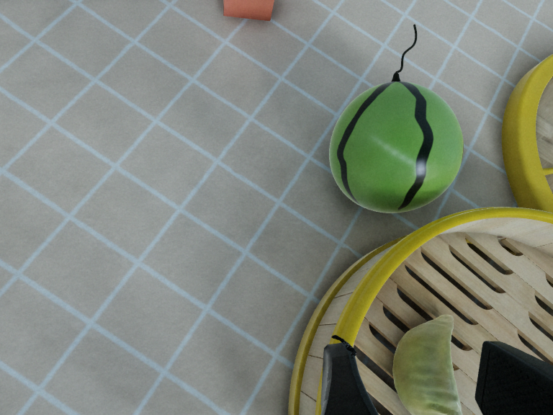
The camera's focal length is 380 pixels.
Question: Given pixel (91, 86) and the green dumpling at (428, 344), return the one farther from the camera.
Answer: It's pixel (91, 86).

Question: How far off is the green striped watermelon ball at (381, 157) from whoever took this picture?
Answer: 0.191 metres, roughly.

Question: Report the depth value at pixel (414, 199).
Answer: The depth is 0.203 metres.

Question: Is pixel (443, 3) farther from the camera than pixel (77, 190)? (yes/no)
Answer: Yes

